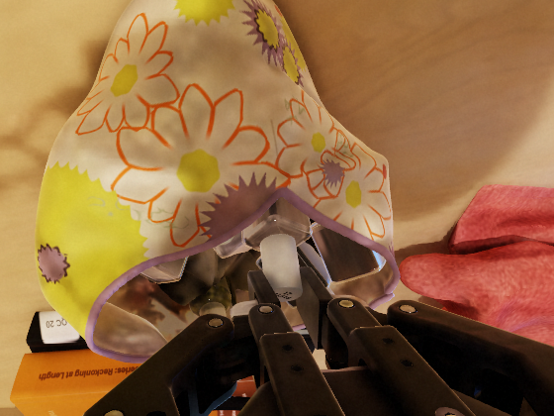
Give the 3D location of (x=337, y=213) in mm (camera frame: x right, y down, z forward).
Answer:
(25, 4, 177)

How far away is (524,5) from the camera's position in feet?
0.749

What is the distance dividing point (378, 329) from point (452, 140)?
199 mm

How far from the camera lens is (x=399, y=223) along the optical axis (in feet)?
1.014

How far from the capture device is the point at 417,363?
9.1cm

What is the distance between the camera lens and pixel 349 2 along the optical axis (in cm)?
20.3

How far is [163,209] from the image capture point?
14.6 cm

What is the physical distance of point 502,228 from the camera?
315mm

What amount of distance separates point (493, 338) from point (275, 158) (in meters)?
0.096

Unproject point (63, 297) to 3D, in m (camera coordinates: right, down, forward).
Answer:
(-0.094, 0.039, 0.137)

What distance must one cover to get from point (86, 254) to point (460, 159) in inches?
9.91

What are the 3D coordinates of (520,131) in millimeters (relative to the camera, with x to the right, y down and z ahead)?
(150, -45, 279)

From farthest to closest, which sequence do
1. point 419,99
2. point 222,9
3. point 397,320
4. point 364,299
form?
point 419,99, point 364,299, point 222,9, point 397,320

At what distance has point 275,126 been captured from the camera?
157mm

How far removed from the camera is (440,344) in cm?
12.6

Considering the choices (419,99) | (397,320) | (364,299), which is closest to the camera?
(397,320)

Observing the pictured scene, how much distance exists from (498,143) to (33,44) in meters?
0.289

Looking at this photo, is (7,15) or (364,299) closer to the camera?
(7,15)

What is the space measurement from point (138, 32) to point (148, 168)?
6.7 centimetres

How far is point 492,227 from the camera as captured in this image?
0.316 metres

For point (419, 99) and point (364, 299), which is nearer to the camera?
point (364, 299)

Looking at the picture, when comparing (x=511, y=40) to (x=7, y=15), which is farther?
(x=511, y=40)

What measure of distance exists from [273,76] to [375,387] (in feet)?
0.405
